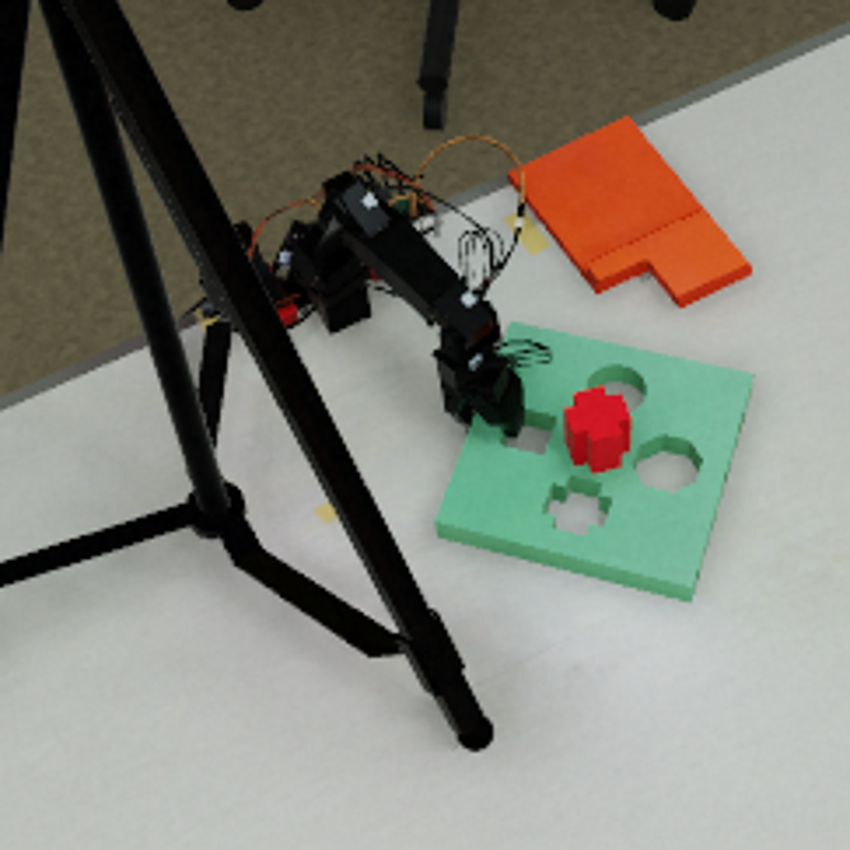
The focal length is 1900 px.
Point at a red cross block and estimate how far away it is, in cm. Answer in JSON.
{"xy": [606, 442], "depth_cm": 123.2}
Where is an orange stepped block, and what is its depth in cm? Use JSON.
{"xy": [592, 215], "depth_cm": 140.9}
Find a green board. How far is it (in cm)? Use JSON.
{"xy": [652, 540], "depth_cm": 122.5}
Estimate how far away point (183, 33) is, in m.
2.662
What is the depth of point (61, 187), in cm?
251.5
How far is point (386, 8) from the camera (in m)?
2.636
